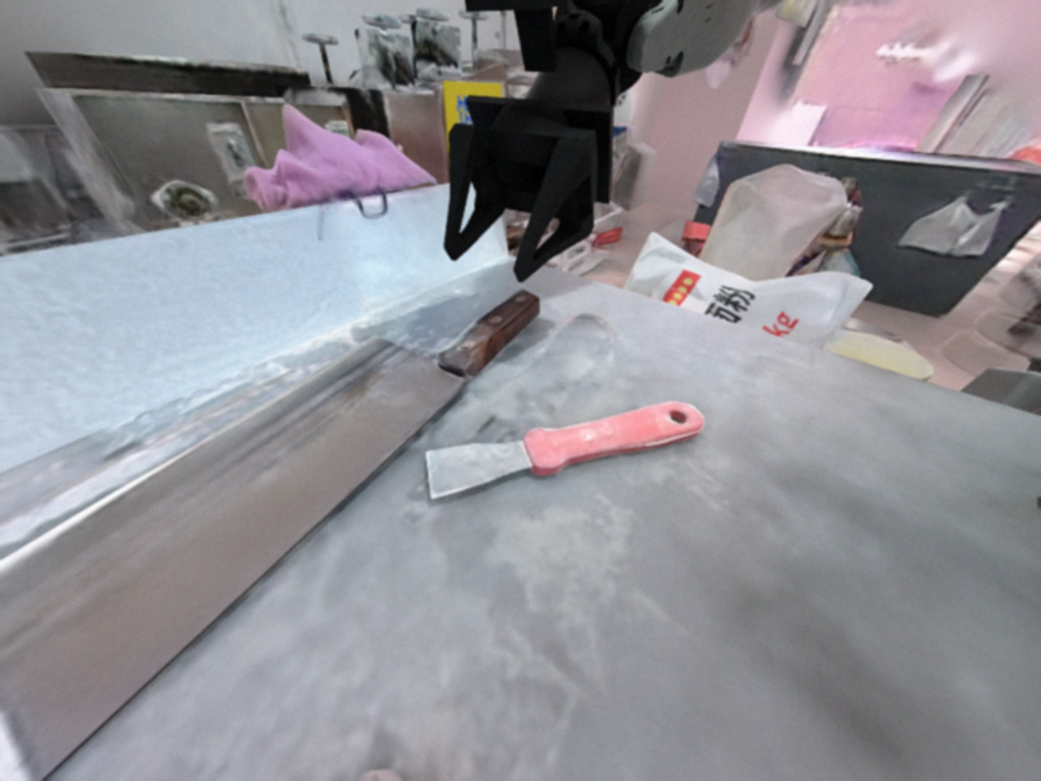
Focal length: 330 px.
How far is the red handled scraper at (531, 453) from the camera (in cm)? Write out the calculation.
Real span ≈ 17.1 cm
Endpoints: (428, 474), (704, 419)
Span in pixels = √((704 − 428)² + (474 − 419)²) = 281 px
Depth = focal length × real span / span in pixels = 330 × 17.1 / 281 = 20.1 cm
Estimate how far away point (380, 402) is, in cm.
20.4
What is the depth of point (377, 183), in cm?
26.1
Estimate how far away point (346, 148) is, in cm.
25.9
